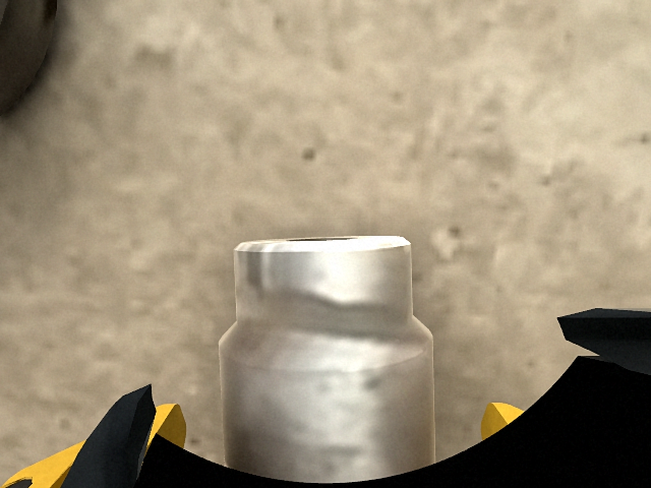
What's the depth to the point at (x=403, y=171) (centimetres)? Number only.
13.6

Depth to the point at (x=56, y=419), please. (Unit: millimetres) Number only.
149

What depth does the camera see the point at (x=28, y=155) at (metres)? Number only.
0.134

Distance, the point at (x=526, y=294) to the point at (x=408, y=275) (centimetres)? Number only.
7.0

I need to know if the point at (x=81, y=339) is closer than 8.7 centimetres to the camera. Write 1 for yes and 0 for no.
0

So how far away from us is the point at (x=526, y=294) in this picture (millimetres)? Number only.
143

